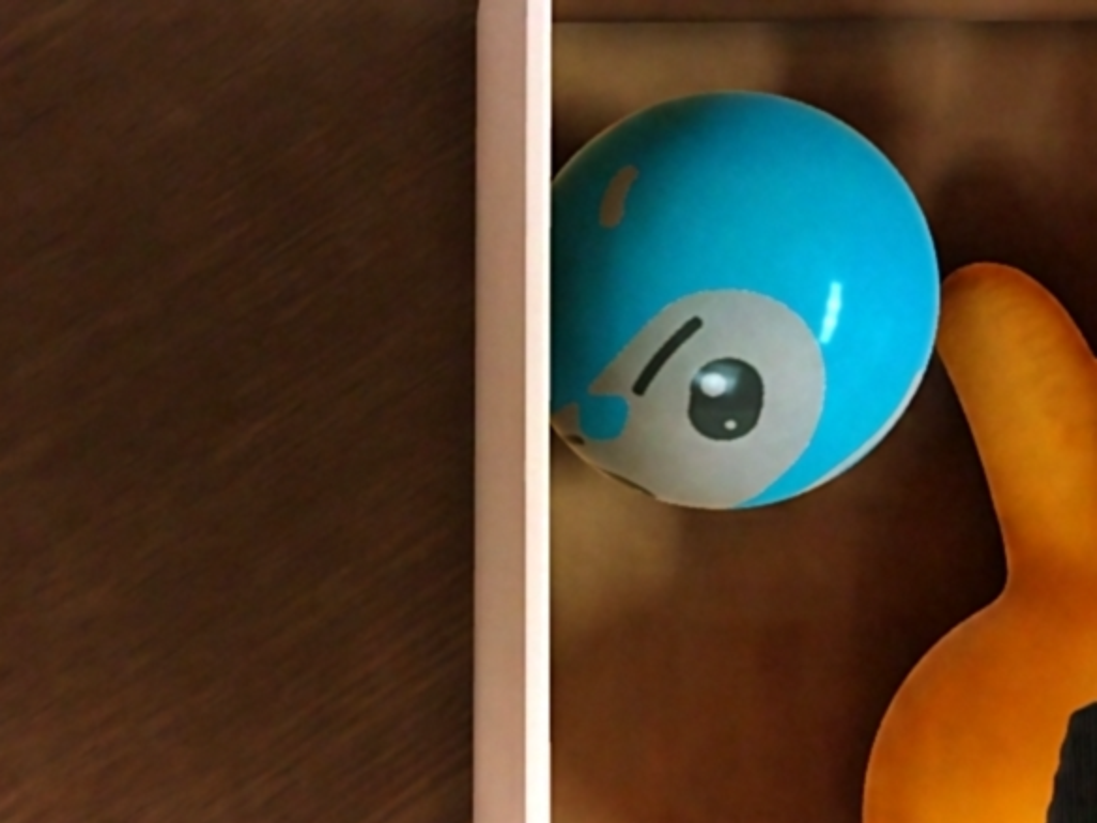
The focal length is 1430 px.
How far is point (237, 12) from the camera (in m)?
0.235
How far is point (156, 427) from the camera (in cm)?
23.6
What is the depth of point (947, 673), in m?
0.199
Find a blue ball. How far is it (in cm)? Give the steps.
Location: (718, 327)
Edges: (743, 90), (743, 506)
Size in the image = 506 - 90 = 416 px
Actual size: about 5.6 cm
Depth = focal length * actual size / size in the image = 1430 * 5.6 / 416 = 19.2 cm
